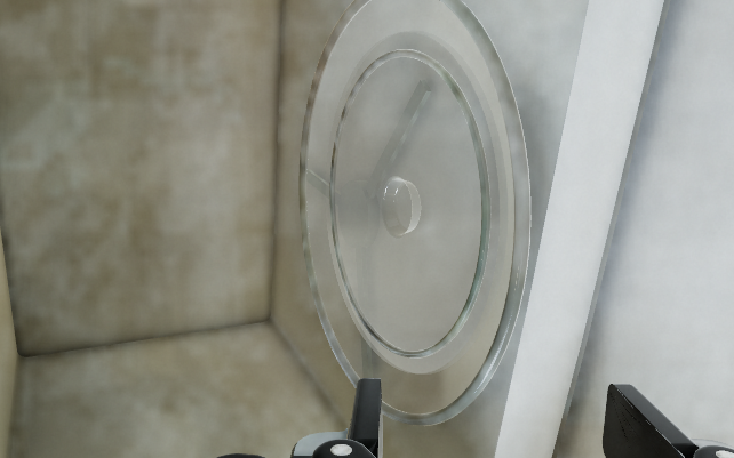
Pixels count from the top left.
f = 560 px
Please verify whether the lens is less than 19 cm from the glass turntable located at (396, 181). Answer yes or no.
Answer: no
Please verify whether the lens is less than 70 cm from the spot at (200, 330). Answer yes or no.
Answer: yes
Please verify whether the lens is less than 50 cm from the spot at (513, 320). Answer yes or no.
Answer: yes
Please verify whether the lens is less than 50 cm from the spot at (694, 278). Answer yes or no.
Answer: yes
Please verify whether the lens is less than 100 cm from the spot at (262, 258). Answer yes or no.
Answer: yes
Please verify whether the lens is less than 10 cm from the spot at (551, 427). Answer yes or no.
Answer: no
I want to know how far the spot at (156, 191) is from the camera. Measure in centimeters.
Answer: ~47.7 cm
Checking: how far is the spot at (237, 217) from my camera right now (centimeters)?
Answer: ~51.6 cm
